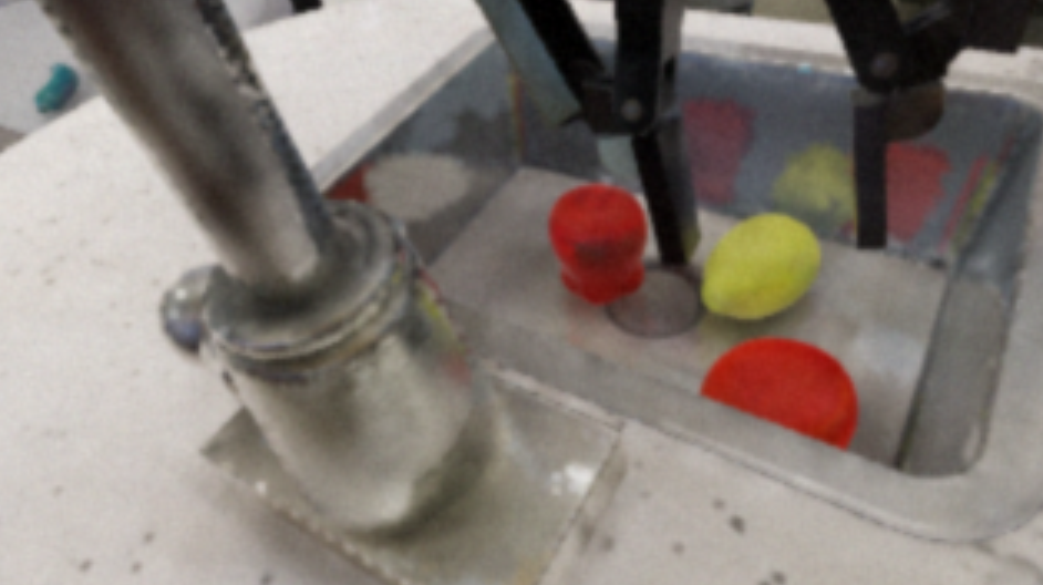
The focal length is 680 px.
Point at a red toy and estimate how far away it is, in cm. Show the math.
Location: (609, 244)
Endpoints: (597, 183), (597, 304)
Span in pixels = 304 - 183 = 121 px
Physical span: about 4.9 cm
Depth = focal length * physical span / span in pixels = 680 * 4.9 / 121 = 27.5 cm
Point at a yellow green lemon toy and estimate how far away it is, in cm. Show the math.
Location: (772, 270)
Endpoints: (704, 265), (820, 265)
Span in pixels = 820 - 704 = 116 px
Physical span: about 4.4 cm
Depth = focal length * physical span / span in pixels = 680 * 4.4 / 116 = 25.8 cm
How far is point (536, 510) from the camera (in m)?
0.141
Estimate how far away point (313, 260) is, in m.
0.106
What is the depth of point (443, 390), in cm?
12.7
